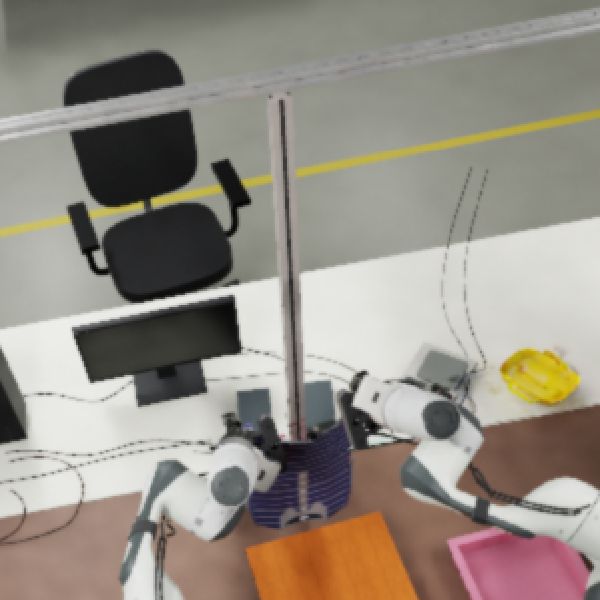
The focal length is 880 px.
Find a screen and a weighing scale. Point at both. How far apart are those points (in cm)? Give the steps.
Screen: at (210, 333), depth ≈ 256.1 cm
Weighing scale: at (413, 367), depth ≈ 260.8 cm
Offset in the image plane ≈ 61.1 cm
Depth offset = 260.8 − 256.1 = 4.7 cm
Distance = √(offset in the image plane² + depth offset²) = √(61.1² + 4.7²) = 61.3 cm
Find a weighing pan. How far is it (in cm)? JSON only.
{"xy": [441, 369], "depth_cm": 257.7}
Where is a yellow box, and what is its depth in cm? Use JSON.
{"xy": [553, 365], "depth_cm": 256.8}
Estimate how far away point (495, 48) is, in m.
1.541
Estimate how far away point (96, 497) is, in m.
2.497
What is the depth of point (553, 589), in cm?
217.9
